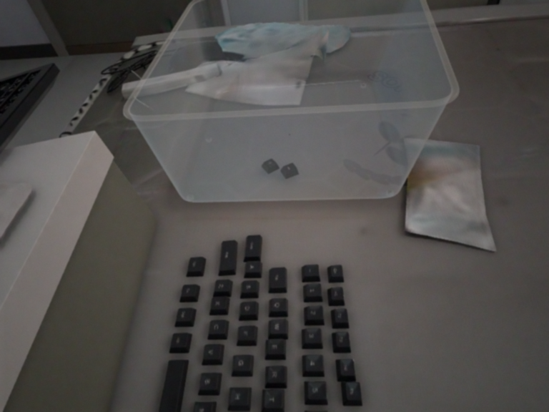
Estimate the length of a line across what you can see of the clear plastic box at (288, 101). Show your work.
Real size ≈ 28.8 cm
Edges: (126, 101), (452, 101)
Apparent size = 452 - 126 = 326 px
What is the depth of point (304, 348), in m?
0.301
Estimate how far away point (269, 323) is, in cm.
31.4
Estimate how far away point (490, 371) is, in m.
0.277
